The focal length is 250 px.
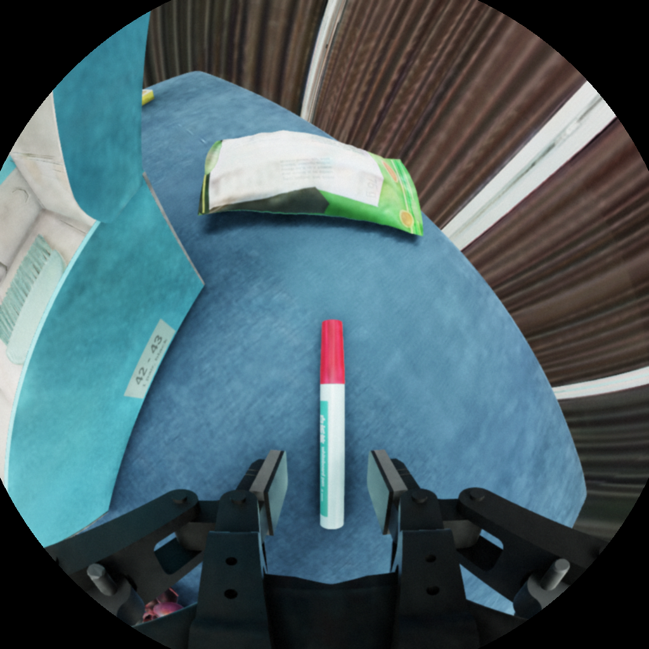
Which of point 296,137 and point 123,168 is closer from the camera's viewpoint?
point 123,168

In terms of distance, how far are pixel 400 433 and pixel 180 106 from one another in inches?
19.22

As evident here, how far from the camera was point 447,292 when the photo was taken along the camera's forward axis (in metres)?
0.207

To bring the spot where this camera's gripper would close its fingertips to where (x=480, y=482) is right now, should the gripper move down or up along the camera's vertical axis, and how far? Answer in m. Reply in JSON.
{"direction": "down", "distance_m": 0.077}

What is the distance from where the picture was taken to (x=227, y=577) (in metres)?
0.026

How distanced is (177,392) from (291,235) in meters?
0.144

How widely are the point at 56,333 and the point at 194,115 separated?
0.340 metres

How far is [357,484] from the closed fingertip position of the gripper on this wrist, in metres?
0.068

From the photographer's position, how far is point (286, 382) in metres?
0.157

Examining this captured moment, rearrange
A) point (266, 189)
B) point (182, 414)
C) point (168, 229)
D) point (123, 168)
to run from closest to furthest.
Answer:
1. point (123, 168)
2. point (168, 229)
3. point (182, 414)
4. point (266, 189)

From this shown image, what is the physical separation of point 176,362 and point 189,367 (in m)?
0.010

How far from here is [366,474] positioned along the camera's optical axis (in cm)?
14.9

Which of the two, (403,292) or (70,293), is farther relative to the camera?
(403,292)

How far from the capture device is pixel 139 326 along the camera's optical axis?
0.345ft

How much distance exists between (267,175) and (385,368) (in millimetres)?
165

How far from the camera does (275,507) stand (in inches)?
2.91

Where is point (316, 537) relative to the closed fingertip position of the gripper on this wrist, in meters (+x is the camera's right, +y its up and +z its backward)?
(-0.007, -0.081, -0.031)

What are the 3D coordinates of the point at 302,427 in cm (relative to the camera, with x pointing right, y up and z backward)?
(-1.4, -6.7, -15.1)

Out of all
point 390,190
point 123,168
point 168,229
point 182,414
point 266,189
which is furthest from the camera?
point 390,190

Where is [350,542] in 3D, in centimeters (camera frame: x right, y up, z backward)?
(1.9, -16.0, -13.1)

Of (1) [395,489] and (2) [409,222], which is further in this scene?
(2) [409,222]

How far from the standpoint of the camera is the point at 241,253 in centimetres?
17.5

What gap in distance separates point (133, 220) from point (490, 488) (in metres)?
0.325

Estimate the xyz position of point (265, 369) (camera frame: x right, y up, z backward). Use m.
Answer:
(-0.039, -0.029, -0.156)

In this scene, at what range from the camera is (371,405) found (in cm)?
16.4

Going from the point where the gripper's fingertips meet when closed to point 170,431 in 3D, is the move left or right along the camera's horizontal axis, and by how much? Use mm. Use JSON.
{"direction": "left", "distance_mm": 102}

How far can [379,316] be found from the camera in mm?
184
